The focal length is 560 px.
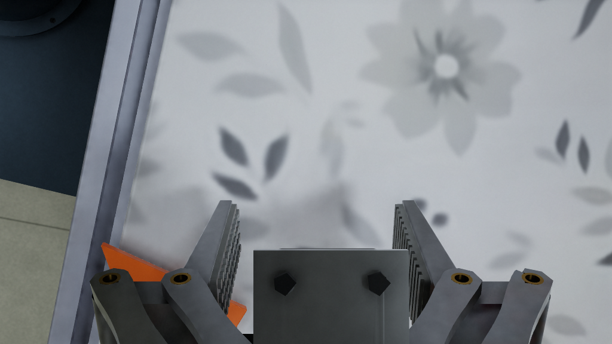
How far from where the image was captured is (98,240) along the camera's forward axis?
27.4 cm

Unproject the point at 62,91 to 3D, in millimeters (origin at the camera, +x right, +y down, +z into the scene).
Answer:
(-298, -98, 681)

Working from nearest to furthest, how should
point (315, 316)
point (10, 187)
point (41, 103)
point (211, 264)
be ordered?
point (315, 316) → point (211, 264) → point (41, 103) → point (10, 187)

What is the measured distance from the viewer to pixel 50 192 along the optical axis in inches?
37.56

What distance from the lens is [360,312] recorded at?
9.6cm

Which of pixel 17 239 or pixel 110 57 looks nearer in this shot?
pixel 110 57

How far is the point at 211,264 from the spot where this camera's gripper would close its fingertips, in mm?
62

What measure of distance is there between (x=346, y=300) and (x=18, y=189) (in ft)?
3.219

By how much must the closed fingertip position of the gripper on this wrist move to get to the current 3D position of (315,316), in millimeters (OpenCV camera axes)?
(-3, 4, -128)

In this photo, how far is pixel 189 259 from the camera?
17.7 centimetres

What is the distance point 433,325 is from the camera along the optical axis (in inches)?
5.47

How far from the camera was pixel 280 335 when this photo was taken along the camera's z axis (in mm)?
96

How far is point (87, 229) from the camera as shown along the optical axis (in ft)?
0.863

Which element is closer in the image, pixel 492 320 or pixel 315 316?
pixel 315 316

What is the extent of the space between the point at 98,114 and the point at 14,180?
0.514m

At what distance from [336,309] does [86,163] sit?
0.640 feet

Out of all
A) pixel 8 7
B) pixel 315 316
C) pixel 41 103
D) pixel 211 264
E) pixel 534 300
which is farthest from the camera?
pixel 41 103

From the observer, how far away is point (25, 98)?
67.6cm

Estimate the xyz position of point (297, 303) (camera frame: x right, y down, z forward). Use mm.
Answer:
(-2, 23, 96)

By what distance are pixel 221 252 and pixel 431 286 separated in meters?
0.068

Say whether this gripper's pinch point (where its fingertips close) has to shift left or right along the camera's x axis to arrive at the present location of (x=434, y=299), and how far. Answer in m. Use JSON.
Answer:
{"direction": "right", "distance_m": 0.030}

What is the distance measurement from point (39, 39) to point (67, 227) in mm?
410

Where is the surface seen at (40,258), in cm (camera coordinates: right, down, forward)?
(-46.3, 15.2, 97.3)

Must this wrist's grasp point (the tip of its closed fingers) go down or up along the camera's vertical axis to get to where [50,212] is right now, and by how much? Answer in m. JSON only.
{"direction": "down", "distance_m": 0.050}

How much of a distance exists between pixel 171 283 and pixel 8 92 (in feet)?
2.034

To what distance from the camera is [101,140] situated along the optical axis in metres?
0.256

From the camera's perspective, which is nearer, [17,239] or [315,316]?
[315,316]
